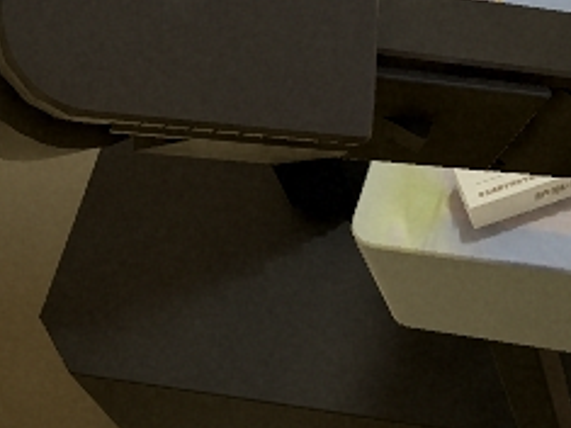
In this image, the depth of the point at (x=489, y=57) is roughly two feet.
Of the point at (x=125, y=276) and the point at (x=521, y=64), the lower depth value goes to the point at (x=521, y=64).
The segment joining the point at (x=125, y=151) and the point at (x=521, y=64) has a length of three feet.
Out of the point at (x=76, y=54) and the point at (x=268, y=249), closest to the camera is the point at (x=76, y=54).
